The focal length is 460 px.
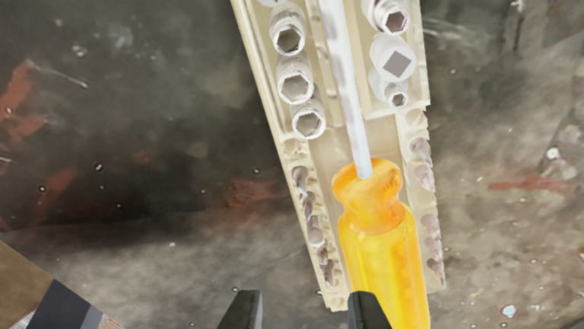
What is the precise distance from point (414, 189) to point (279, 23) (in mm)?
84

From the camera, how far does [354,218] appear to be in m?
0.169

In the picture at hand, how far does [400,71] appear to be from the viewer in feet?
0.466

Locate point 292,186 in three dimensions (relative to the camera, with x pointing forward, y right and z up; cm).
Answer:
(18.8, 0.0, -0.9)

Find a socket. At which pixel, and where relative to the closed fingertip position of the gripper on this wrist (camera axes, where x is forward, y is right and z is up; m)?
(287, 27), offset (0.032, -0.004, 0.071)

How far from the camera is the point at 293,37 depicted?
0.469 feet

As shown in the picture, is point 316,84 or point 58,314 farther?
point 58,314

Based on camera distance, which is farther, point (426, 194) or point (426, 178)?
point (426, 194)

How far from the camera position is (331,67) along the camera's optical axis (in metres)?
0.159

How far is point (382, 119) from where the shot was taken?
0.569 ft

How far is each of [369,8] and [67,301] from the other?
38.7cm

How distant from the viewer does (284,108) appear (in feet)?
0.572

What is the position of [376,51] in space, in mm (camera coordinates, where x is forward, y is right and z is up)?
(144, 26, 35)

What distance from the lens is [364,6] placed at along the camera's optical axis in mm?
148

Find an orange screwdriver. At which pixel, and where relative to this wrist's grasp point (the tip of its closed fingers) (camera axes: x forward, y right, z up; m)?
(382, 238), offset (0.065, 0.030, 0.005)

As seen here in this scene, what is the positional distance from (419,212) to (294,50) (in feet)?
0.286

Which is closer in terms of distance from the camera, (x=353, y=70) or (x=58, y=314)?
(x=353, y=70)

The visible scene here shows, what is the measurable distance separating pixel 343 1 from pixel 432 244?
104 mm

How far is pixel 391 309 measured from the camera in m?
0.184
